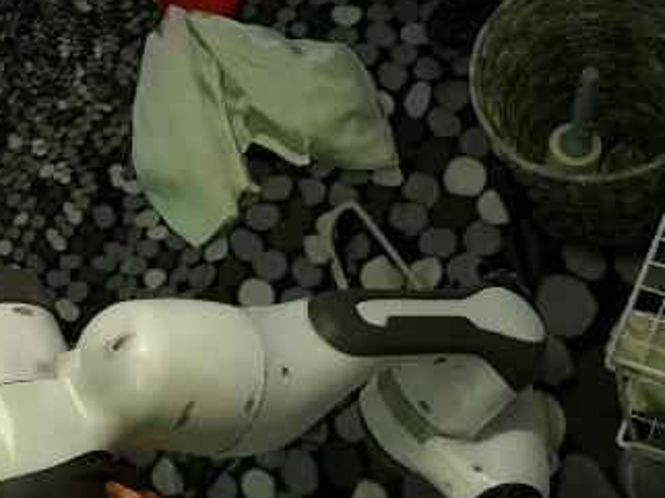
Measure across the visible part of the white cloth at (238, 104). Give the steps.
True size ≈ 32.1 cm
Edge pixels: (132, 150), (355, 55)
Size in the image = √((355 − 132)² + (150 − 55)²) = 242 px
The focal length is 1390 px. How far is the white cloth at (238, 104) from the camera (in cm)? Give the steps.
Depth = focal length × true size / size in the image = 1390 × 32.1 / 242 = 184.4 cm
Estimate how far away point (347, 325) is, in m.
1.026
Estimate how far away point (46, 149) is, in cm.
188.6
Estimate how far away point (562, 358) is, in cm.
164.9
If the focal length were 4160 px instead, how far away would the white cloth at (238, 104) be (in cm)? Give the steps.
Depth = focal length × true size / size in the image = 4160 × 32.1 / 242 = 551.8 cm
